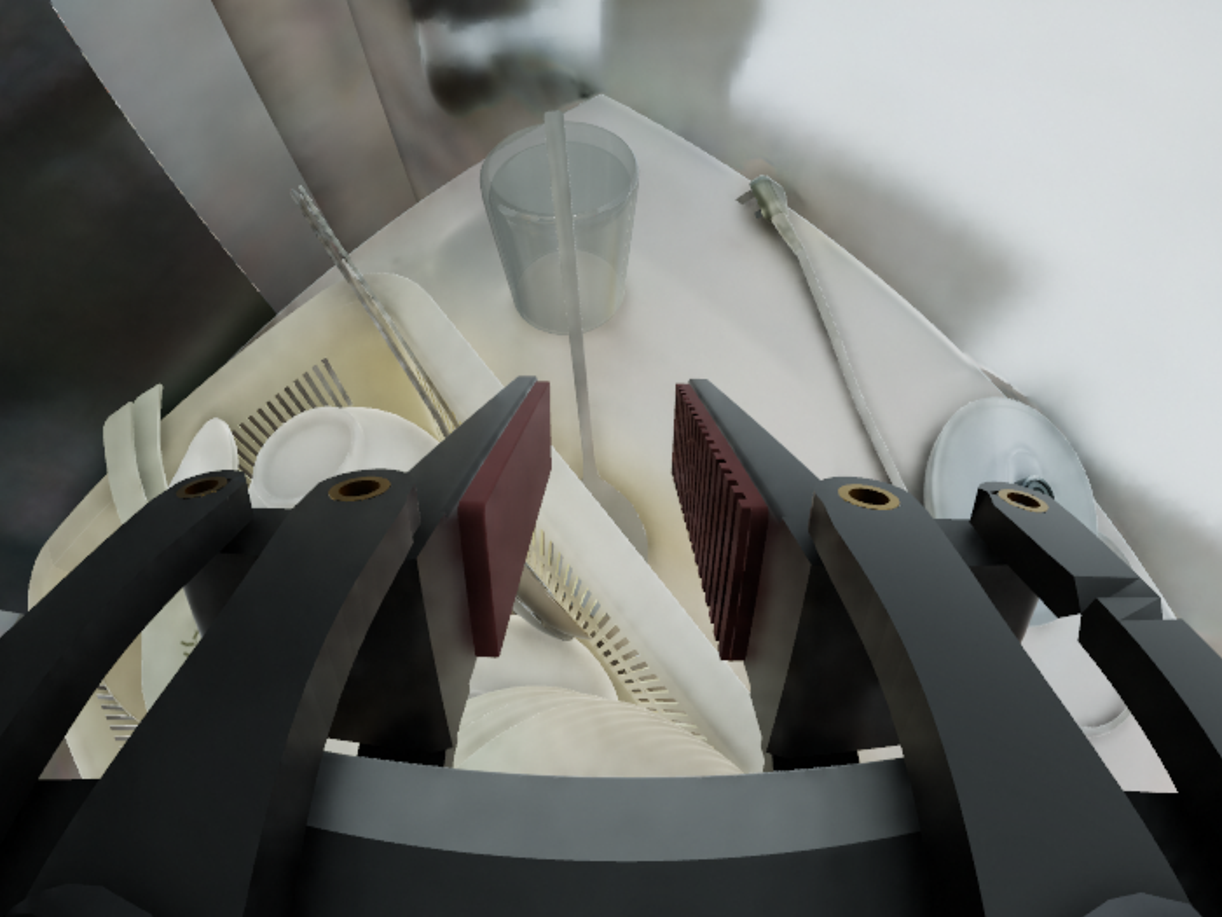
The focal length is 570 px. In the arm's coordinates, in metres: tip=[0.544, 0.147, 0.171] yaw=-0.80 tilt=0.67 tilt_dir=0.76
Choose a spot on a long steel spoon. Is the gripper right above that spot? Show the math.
Long steel spoon: pixel (559, 154)
Going straight down, the gripper lands at: (607, 517)
Offset right in the picture ≈ -0.024 m
Offset up in the picture ≈ 0.162 m
Picture right, in the arm's axes = (cos(yaw), sin(yaw)) = (cos(-0.80), sin(-0.80)) = (0.697, -0.717)
Picture up, in the arm's axes = (-sin(yaw), cos(yaw)) = (0.717, 0.697)
Move = offset right * picture right + offset up * picture up = -0.024 * (0.697, -0.717) + 0.162 * (0.717, 0.697) = (0.099, 0.130) m
Goal = tip + move = (0.544, 0.147) + (0.099, 0.130) = (0.643, 0.277) m
Distance to move = sqrt(0.099^2 + 0.130^2) = 0.163 m
Lined up (within 0.02 m)? 0.163 >= 0.02, so no
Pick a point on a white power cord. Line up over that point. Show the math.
White power cord: pixel (760, 186)
Going straight down, the gripper lands at: (607, 517)
Offset right in the picture ≈ 0.106 m
Offset up in the picture ≈ 0.261 m
Picture right, in the arm's axes = (cos(yaw), sin(yaw)) = (cos(-0.80), sin(-0.80)) = (0.697, -0.717)
Picture up, in the arm's axes = (-sin(yaw), cos(yaw)) = (0.717, 0.697)
Move = offset right * picture right + offset up * picture up = 0.106 * (0.697, -0.717) + 0.261 * (0.717, 0.697) = (0.261, 0.106) m
Goal = tip + move = (0.544, 0.147) + (0.261, 0.106) = (0.805, 0.253) m
Distance to move = sqrt(0.261^2 + 0.106^2) = 0.282 m
Lined up before the move (within 0.02 m)? 0.282 >= 0.02, so no
